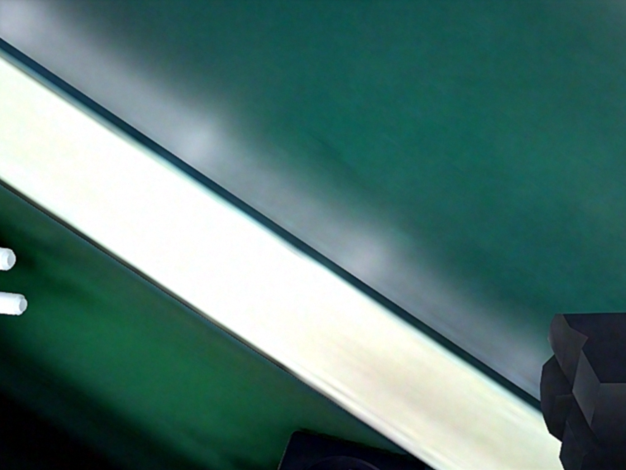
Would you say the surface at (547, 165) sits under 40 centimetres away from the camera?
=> Yes
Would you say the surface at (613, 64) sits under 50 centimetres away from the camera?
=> Yes
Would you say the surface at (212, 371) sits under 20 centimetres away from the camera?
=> No
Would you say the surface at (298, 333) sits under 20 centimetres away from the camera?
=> No
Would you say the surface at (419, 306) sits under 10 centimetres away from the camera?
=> No
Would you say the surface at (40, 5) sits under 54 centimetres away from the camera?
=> Yes
